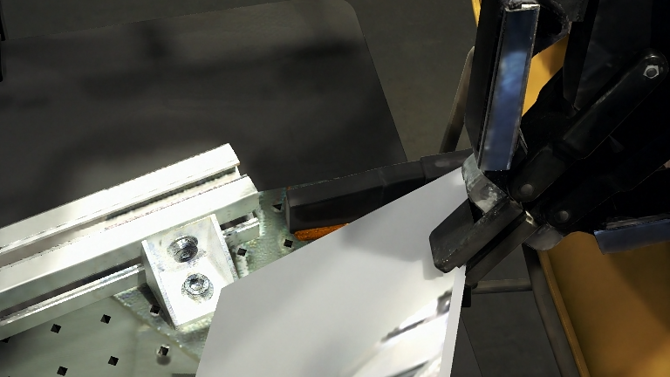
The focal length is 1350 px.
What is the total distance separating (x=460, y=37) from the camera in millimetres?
1906

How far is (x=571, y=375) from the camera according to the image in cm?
84.8

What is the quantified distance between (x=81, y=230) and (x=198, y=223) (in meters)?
0.06

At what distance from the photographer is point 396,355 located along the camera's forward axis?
0.46 meters

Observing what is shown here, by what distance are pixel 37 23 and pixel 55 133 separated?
117.3cm

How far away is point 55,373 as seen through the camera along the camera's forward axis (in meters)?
0.67

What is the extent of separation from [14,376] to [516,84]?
351mm

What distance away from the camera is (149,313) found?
0.69 metres

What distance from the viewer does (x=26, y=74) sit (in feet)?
2.62

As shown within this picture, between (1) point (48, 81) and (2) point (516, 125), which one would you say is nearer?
(2) point (516, 125)

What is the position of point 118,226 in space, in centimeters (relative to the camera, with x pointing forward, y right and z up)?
(67.5, -10.9, -1.9)

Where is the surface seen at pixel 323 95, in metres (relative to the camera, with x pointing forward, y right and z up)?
(0.798, -0.007, 0.055)

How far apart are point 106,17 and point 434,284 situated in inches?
59.50

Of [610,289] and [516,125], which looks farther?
[610,289]

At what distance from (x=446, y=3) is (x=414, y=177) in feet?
4.18

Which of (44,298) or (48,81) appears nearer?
(44,298)

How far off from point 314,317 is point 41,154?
0.30 meters

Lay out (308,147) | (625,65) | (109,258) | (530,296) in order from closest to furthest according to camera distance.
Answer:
(625,65), (109,258), (308,147), (530,296)

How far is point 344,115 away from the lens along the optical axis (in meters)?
0.79

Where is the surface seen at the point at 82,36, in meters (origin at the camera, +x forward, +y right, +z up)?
(0.821, -0.154, 0.093)

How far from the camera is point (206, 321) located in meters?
0.69

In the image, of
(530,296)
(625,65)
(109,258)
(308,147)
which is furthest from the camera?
(530,296)

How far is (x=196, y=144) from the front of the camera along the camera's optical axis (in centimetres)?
77.2
